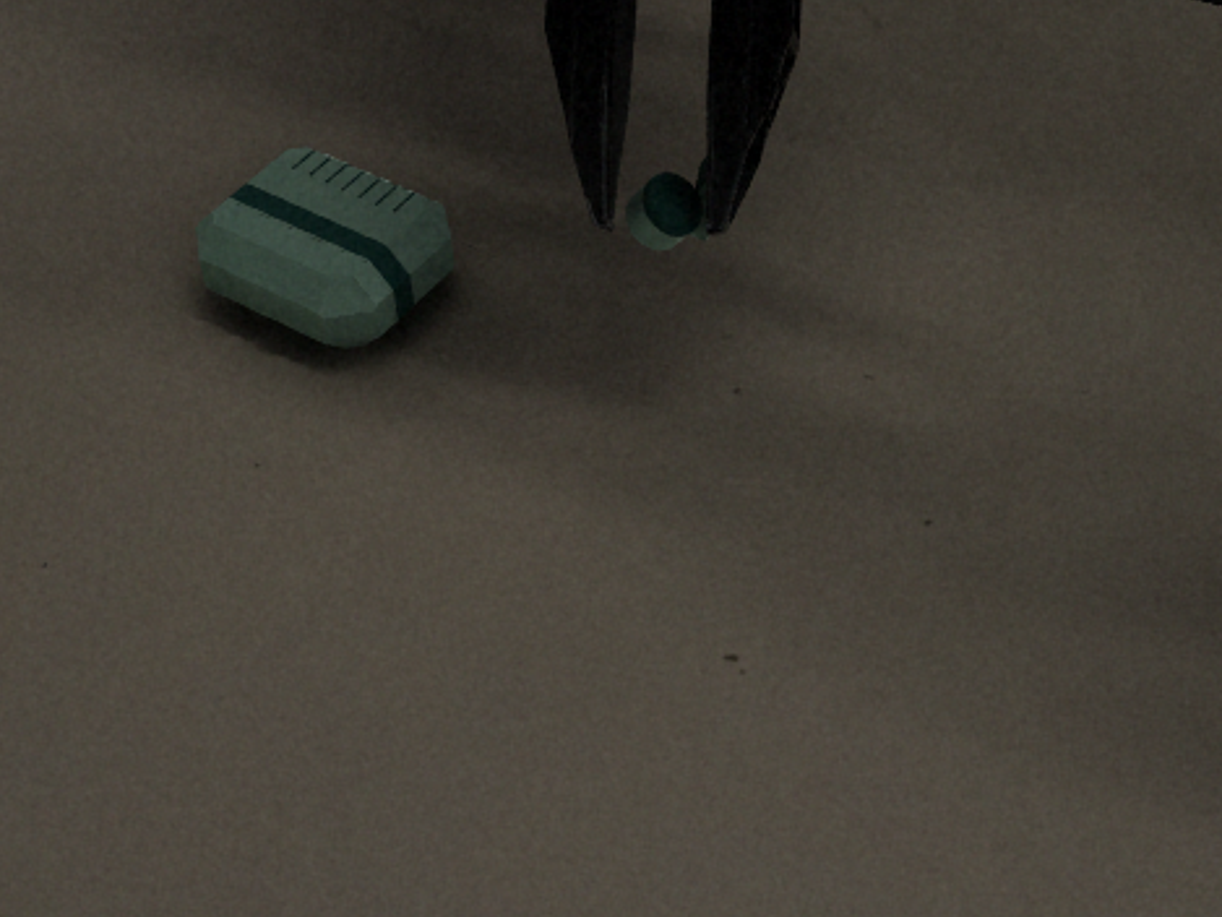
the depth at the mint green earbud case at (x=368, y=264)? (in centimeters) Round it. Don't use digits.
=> forty-six centimetres
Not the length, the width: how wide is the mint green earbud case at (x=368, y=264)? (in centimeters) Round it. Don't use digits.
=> five centimetres
